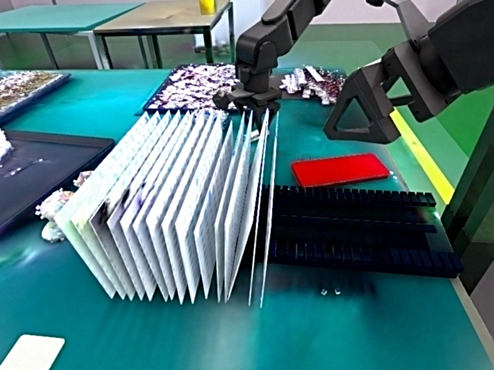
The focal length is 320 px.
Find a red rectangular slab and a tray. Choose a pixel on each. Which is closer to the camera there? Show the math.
Red rectangular slab: pixel (305, 178), depth ≈ 57.3 cm
Tray: pixel (13, 96), depth ≈ 92.0 cm
Comparison: 57.3 < 92.0
Closer: red rectangular slab
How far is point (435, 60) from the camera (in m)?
0.253
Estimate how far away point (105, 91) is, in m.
1.005
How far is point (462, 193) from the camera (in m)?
0.833
